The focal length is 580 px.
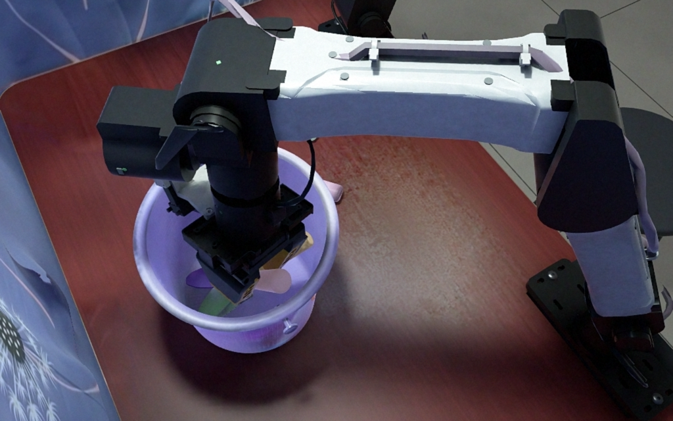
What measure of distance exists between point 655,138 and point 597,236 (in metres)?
0.949

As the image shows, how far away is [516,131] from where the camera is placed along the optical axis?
357 mm

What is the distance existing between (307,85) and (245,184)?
0.388 feet

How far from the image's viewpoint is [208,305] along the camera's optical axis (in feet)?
2.278

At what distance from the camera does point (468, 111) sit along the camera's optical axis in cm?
35.4

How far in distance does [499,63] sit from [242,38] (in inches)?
6.33

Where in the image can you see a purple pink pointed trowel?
(275,276)

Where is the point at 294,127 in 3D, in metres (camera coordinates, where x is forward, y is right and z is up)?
(0.373, -0.027, 0.053)

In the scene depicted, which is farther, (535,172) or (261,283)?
(261,283)

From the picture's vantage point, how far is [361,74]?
0.352m

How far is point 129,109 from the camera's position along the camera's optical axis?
0.418 metres

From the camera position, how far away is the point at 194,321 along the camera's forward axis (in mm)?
525

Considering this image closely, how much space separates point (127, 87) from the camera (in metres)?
0.429

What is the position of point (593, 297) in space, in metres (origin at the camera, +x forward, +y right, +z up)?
(0.556, 0.246, -0.083)

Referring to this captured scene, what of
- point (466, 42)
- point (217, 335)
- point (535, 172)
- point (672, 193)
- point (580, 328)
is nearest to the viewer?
point (466, 42)

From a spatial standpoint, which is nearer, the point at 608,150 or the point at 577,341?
the point at 608,150

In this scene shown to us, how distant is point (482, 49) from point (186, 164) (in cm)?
23.3

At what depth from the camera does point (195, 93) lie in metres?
0.352
